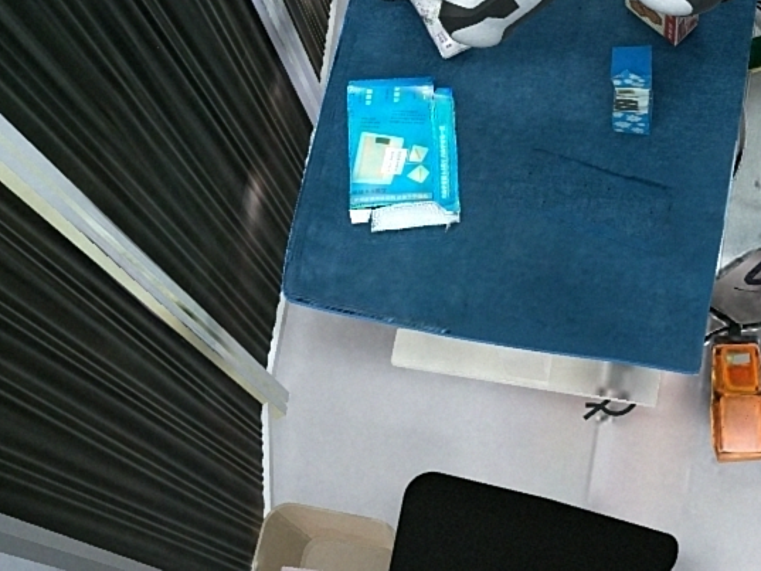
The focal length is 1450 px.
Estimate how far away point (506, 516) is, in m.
2.164
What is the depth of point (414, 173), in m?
2.080
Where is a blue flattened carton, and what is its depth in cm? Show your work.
Location: (411, 136)
Edge pixels: (350, 156), (456, 153)
Apparent size = sqrt((456 - 350)^2 + (156 - 153)^2) = 106 px
Physical size ≈ 15.5 cm
Distance = focal length * physical size / apparent size = 1450 * 15.5 / 106 = 212.0 cm
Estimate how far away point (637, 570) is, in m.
2.116
